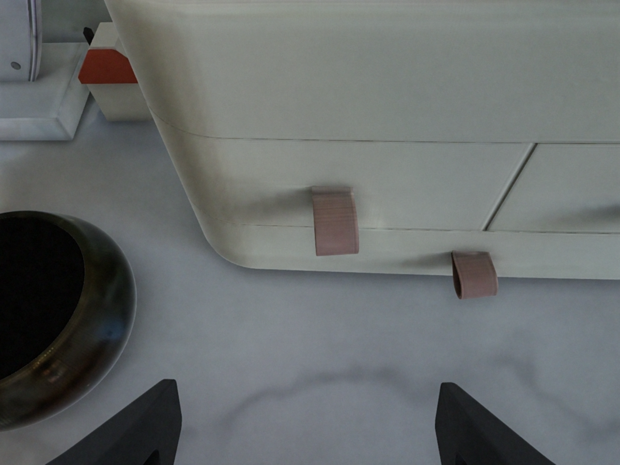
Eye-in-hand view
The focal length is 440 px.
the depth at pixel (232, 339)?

217 mm.

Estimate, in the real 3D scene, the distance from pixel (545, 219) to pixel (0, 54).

317 mm.

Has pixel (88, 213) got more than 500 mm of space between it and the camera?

No.

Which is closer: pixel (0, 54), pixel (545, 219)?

Pixel (545, 219).

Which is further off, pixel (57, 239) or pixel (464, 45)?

Pixel (57, 239).

